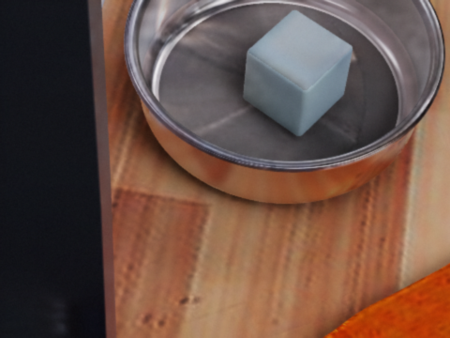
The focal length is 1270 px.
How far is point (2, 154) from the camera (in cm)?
18.8
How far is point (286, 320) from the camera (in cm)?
37.2
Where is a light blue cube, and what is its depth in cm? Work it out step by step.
Position in the image: (302, 49)
Endpoints: (266, 114), (325, 29)
Size in pixels = √((325 − 266)² + (114 − 29)²) = 103 px
Physical size ≈ 3.3 cm
Distance from the camera = focal length × physical size / size in pixels = 1270 × 3.3 / 103 = 40.7 cm
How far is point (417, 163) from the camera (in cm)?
40.8
